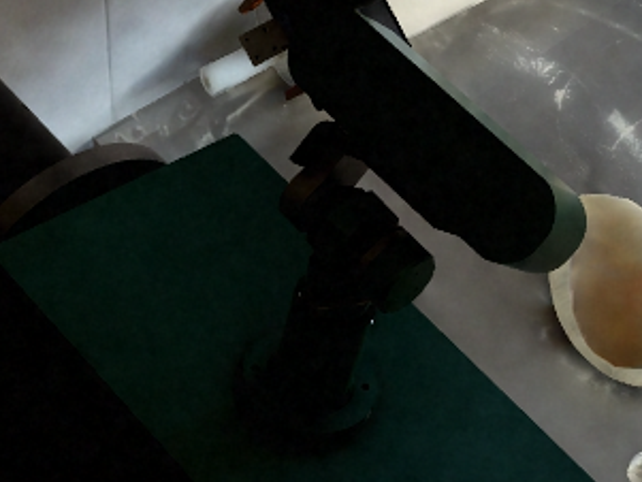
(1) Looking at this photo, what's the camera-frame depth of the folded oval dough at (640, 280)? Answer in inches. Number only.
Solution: 53.4
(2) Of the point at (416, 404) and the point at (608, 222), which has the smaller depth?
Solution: point at (416, 404)
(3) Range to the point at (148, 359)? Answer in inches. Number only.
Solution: 34.0
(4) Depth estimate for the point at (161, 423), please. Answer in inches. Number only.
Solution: 33.0
